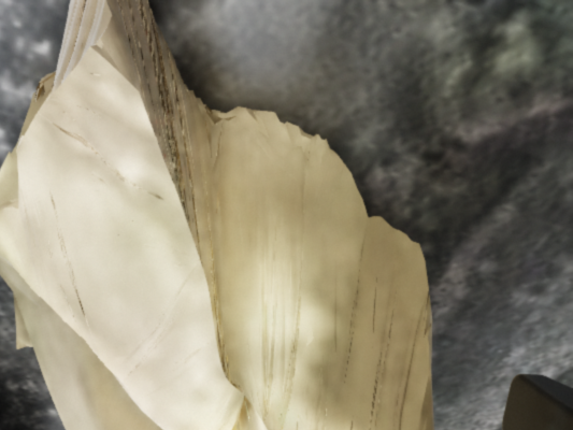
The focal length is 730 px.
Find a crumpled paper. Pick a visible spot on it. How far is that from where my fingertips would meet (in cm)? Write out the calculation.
Where the fingertips would meet: pixel (230, 393), depth ≈ 11.1 cm
Crumpled paper: pixel (235, 384), depth ≈ 9.5 cm
Ahead = object depth - fingertip depth = 9.5 - 11.1 = -1.6 cm
Right of the fingertips ≈ 0.1 cm
Down from the fingertips ≈ -0.4 cm
Total distance = √(ahead² + right² + down²) = √((-1.6)² + 0.1² + (-0.4)²) = 1.7 cm
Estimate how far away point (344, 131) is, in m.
0.12
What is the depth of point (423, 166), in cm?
12.0
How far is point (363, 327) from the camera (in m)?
0.10
